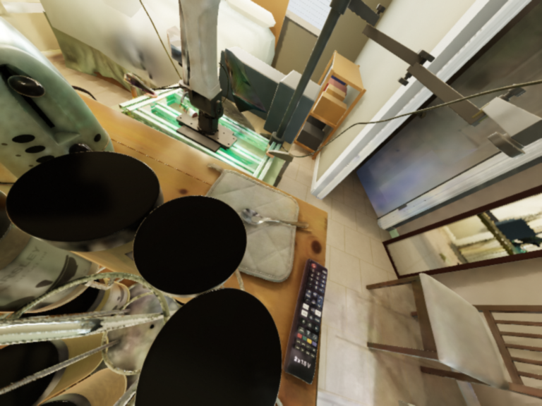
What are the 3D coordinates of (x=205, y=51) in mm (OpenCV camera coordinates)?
(-141, -324, 351)

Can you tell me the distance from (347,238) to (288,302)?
154.7 centimetres

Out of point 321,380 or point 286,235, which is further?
point 321,380

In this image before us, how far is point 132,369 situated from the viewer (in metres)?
0.187

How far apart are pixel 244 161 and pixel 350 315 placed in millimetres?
1361

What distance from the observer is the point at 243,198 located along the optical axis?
36.9cm

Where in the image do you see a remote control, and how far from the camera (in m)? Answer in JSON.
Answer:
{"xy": [308, 311], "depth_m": 0.275}

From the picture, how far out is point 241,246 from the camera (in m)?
0.077

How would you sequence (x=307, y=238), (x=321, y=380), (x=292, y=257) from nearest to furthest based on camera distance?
(x=292, y=257), (x=307, y=238), (x=321, y=380)

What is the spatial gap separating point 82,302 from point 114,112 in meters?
0.433

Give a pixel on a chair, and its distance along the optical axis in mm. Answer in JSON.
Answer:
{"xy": [442, 336], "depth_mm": 850}

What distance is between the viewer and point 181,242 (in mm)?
68

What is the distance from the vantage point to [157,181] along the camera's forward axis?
0.258 ft

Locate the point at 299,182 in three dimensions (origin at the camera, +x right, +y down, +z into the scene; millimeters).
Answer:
(323, -227, 1853)

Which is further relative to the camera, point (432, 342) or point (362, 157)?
point (362, 157)

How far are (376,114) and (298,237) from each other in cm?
130.5

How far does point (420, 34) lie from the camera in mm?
1111

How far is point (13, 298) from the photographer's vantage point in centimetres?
7.5

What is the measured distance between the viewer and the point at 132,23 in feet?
4.007
